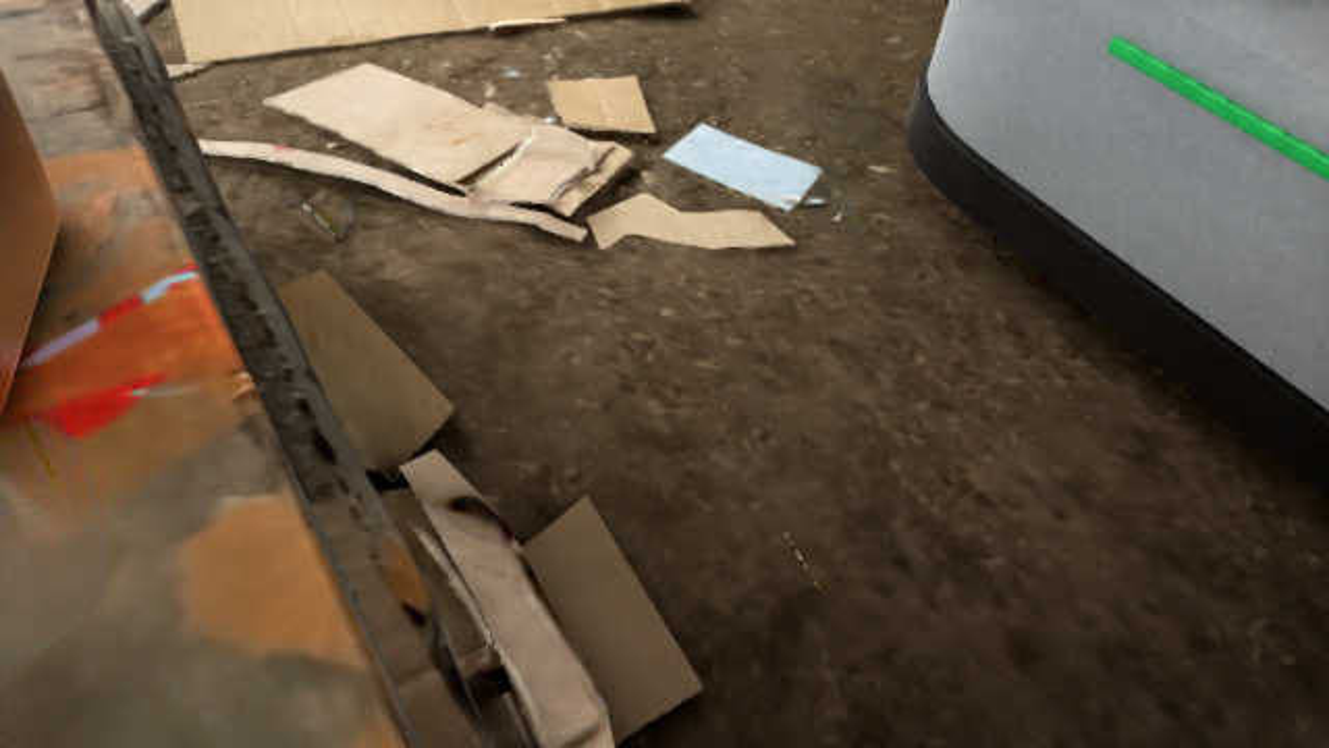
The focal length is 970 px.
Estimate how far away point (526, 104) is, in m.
0.858
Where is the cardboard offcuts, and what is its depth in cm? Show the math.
Pixel: (489, 576)
Edge pixels: (482, 619), (541, 589)
Size in the image = sqrt((541 - 482)**2 + (619 - 589)**2) = 66 px
Real size ~ 2.9 cm
Distance from the camera = focal length * real size / size in the image = 970 * 2.9 / 66 = 42.6 cm
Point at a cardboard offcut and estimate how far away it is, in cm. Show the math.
Pixel: (657, 221)
Edge pixels: (588, 221), (770, 221)
Size in the image = 770 - 588 = 182 px
Real size ~ 14.5 cm
Distance from the camera = focal length * real size / size in the image = 970 * 14.5 / 182 = 77.3 cm
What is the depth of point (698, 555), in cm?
51.2
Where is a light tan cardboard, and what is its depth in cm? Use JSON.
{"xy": [470, 138], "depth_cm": 79.1}
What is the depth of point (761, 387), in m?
0.618
